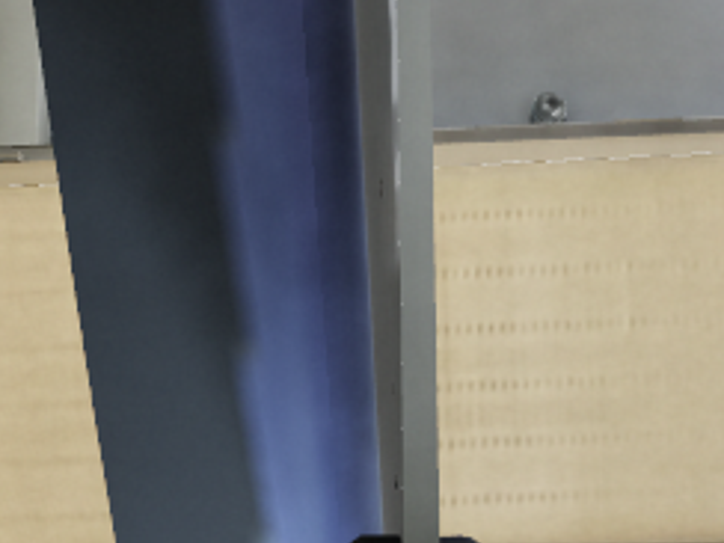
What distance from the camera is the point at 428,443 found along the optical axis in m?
0.106

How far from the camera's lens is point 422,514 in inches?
4.12

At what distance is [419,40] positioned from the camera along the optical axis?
113mm

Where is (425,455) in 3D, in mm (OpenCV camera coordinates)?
(4, 10, 106)

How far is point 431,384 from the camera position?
107mm

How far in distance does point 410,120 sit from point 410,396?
17mm

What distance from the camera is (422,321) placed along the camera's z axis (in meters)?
0.108

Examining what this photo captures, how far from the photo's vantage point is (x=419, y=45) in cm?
11.3

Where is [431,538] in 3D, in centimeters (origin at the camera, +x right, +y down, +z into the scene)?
(0.4, 1.5, 10.4)

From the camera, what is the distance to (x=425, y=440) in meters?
0.106

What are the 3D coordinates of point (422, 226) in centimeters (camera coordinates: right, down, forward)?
(0.4, -0.3, 11.0)

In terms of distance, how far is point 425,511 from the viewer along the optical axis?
0.343ft

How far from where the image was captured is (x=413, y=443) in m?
0.106
